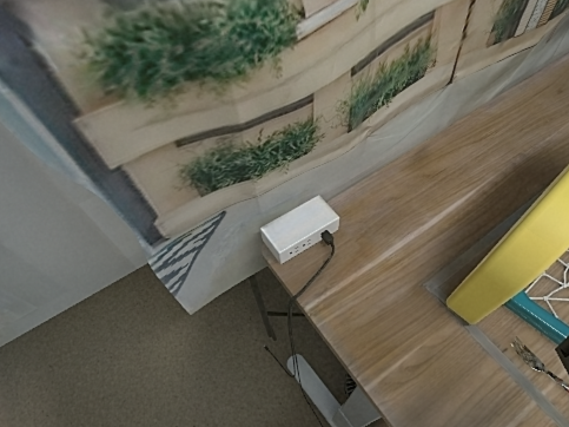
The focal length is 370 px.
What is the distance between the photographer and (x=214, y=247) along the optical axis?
741 mm

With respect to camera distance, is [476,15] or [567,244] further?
[476,15]

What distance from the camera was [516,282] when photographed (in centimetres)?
45.6

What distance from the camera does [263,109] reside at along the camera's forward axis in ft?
1.706

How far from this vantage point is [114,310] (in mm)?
1597

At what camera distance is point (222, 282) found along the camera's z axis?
0.841 meters

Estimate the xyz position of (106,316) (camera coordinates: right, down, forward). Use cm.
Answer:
(-75.7, 45.3, 158.4)

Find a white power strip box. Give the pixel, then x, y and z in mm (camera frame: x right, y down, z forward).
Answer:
(283, 243), at (0, 60, 678)

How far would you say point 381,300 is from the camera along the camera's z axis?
0.650 metres

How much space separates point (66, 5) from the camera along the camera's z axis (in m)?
0.353

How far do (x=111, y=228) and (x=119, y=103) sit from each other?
1146mm

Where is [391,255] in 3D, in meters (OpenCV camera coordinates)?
(0.212, 0.086, 0.702)

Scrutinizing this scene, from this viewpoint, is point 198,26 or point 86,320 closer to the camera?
point 198,26

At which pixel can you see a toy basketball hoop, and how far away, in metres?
(507, 277), 0.463 metres

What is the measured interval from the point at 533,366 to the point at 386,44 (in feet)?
1.899

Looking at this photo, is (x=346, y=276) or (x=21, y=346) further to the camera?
(x=21, y=346)

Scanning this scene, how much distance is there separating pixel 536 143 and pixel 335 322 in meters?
0.656

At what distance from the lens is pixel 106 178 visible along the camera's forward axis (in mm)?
500

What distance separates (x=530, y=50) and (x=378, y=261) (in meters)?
0.610
